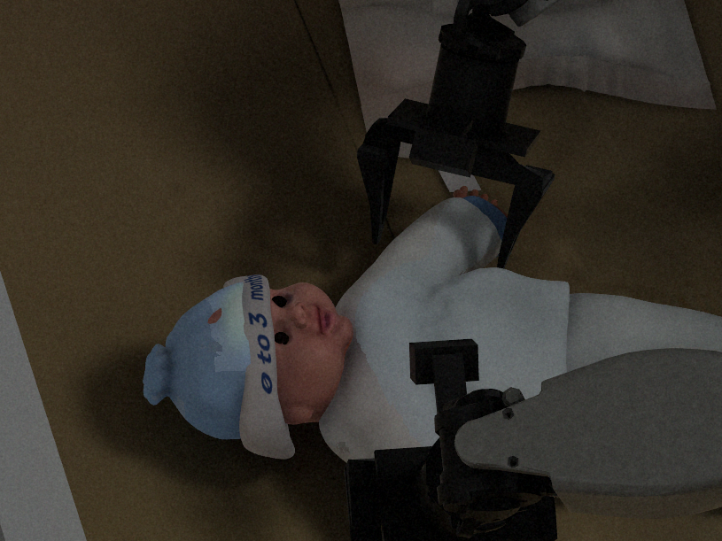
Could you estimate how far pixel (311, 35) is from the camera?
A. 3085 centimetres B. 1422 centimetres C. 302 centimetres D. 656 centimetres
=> C.
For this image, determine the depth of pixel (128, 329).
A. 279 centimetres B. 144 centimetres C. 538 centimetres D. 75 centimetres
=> A.
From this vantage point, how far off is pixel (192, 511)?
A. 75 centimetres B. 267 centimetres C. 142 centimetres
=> B.
